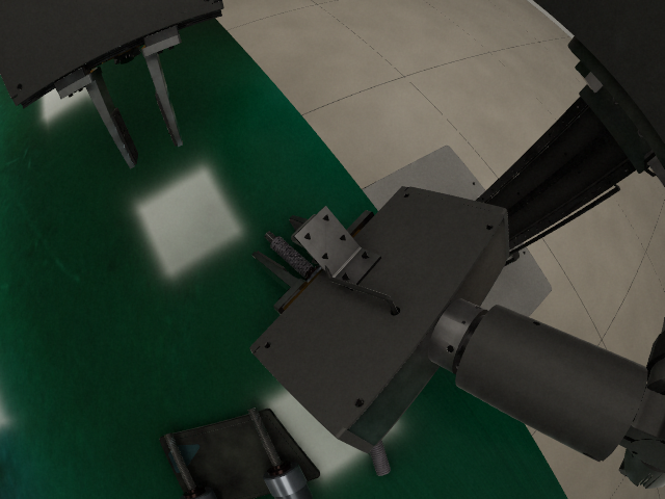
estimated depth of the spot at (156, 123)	13 inches
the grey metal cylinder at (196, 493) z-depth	8 inches
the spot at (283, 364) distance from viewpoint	7 inches
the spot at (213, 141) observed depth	13 inches
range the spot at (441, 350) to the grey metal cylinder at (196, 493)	9 inches
